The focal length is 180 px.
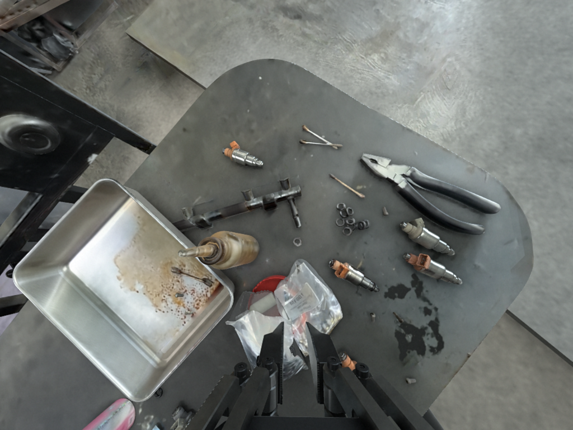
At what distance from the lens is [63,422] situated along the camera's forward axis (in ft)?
0.986

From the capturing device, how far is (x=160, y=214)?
0.285 m

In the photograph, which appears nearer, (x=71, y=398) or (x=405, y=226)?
(x=405, y=226)

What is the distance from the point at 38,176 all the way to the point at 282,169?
0.376 meters

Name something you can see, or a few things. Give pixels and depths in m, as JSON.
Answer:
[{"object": "black handled pliers", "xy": [470, 199], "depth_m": 0.246}, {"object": "fuel injector", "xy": [419, 262], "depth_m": 0.241}, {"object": "metal tray", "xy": [93, 302], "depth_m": 0.289}, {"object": "fuel rail", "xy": [252, 203], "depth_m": 0.284}, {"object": "tan squeeze bottle", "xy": [243, 243], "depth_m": 0.227}]

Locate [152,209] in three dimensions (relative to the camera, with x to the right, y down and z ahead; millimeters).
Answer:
(-211, -9, 277)

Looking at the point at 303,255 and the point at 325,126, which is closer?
the point at 303,255

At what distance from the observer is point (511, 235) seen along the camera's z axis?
0.251 metres

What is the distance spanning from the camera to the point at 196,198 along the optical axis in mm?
321

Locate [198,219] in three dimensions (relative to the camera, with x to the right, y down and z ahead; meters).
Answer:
(-0.145, 0.007, 0.291)

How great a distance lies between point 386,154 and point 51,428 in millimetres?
735

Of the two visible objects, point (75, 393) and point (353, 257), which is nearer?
point (353, 257)

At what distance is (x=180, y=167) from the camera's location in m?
0.333

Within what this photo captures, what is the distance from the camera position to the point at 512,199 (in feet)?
0.841

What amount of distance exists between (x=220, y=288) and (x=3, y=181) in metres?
0.334

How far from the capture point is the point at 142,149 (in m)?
0.365

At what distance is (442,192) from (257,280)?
0.310 metres

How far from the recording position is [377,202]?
0.280 m
